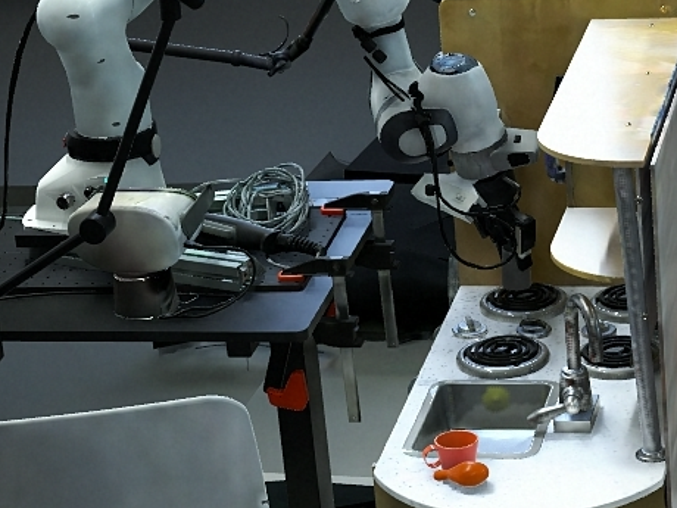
In camera coordinates, the dark short cylinder at column 136, row 295 has a depth of 3.81 meters.
The depth of the coiled grey cable at column 253, row 181 is 4.12 meters.
The depth of the enabling switch at column 268, row 243 is 3.95 meters.
In camera coordinates, the tap lever at column 552, row 411 has a depth of 3.67 meters.
Seen from the camera, the faucet at column 573, row 339 lies at a depth of 3.68 meters.
